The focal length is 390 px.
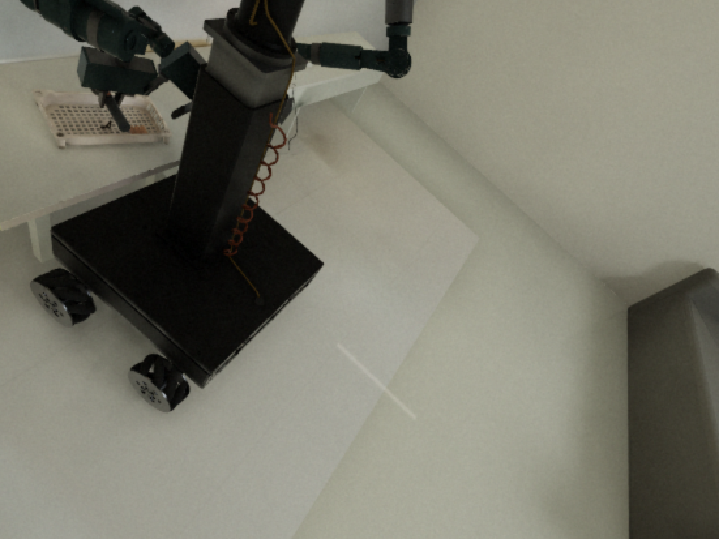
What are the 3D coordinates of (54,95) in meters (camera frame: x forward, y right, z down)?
(1.005, -0.798, -0.452)

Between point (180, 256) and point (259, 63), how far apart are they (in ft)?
2.049

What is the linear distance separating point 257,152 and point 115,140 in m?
0.438

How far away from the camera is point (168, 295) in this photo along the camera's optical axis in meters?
1.036

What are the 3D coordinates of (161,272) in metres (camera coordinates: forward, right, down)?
(1.061, -0.547, 0.007)

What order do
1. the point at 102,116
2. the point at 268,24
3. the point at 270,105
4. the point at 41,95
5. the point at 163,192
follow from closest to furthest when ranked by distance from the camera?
the point at 268,24, the point at 270,105, the point at 41,95, the point at 102,116, the point at 163,192

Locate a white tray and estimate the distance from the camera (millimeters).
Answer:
(48,103), 1007 millimeters

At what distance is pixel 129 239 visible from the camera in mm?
1069

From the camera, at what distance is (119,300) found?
101.0 centimetres

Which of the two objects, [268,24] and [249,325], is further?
[249,325]

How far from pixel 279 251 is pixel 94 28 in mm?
838

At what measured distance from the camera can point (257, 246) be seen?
1.275 metres

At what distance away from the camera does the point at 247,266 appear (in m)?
1.209

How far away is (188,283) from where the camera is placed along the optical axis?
3.549 ft

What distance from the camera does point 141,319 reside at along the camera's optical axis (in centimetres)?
100.5

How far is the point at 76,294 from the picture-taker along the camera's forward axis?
1025 millimetres

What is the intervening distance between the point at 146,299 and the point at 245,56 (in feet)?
2.137

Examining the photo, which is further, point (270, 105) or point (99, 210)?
point (99, 210)
